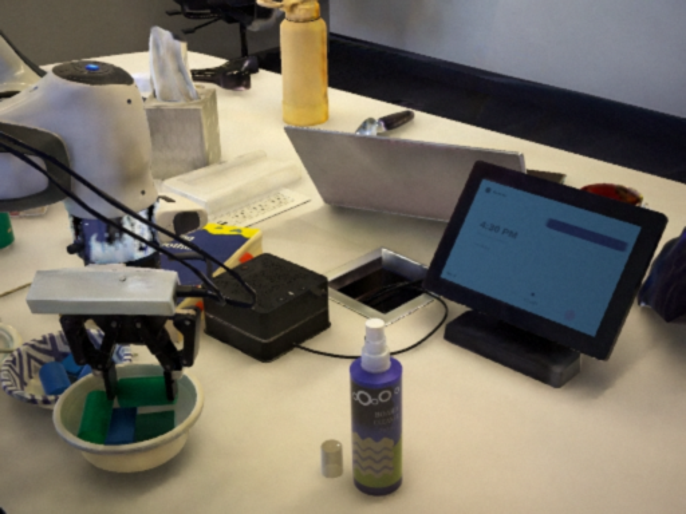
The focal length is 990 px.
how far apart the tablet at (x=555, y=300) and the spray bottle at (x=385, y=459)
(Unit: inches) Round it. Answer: 12
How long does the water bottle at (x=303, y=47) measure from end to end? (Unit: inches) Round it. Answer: 8
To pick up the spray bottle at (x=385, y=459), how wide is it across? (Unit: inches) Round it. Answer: 2
